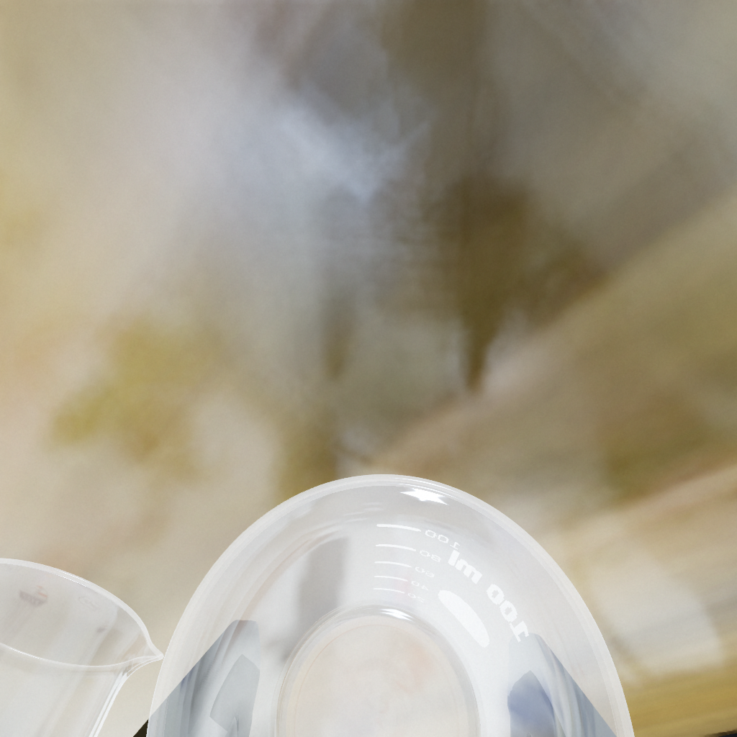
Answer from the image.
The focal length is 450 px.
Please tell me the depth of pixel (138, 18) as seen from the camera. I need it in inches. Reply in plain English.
Looking through the camera, pixel (138, 18) is about 3.0 inches away.
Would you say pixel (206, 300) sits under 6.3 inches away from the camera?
yes
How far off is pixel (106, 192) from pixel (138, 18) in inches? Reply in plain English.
Measured point to point, pixel (138, 18) and pixel (106, 192) are 1.3 inches apart.
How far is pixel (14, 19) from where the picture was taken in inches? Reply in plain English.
The camera sees pixel (14, 19) at a depth of 3.1 inches.
